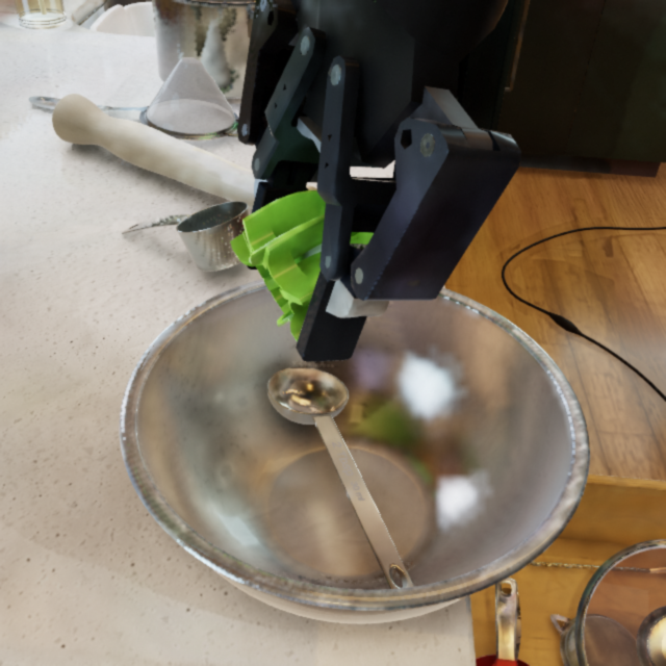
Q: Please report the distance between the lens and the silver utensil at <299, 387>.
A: 0.392 meters
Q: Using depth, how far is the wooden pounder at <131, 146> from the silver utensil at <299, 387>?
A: 0.326 meters
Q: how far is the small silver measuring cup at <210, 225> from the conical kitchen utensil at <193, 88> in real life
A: 0.209 meters
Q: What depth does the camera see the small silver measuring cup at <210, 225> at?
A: 0.530 meters
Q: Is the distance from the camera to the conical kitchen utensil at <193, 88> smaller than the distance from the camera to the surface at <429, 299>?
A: no
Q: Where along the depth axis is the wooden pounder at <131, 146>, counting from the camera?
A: 0.608 meters
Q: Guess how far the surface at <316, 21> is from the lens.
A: 0.239 meters
